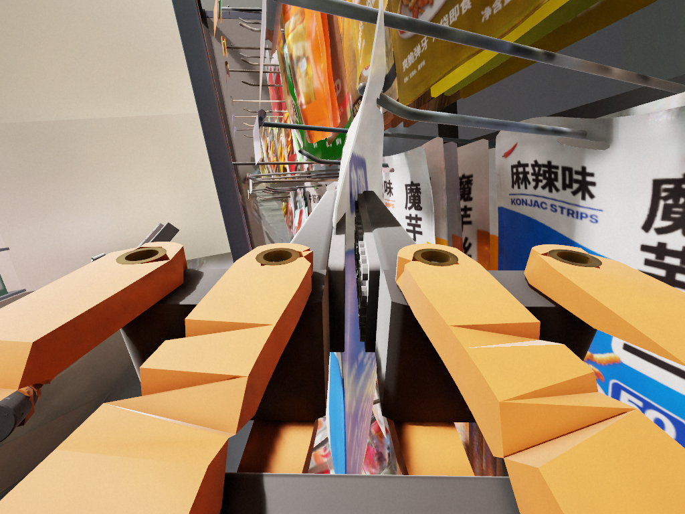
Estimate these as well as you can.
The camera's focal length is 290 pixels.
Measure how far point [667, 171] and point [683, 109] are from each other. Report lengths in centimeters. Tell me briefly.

Best guess: 3.0 cm.

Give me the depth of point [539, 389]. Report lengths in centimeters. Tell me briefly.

1.9 cm, roughly.

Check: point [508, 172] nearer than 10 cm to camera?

no

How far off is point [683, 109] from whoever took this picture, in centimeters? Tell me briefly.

Somewhere near 13.9 cm.

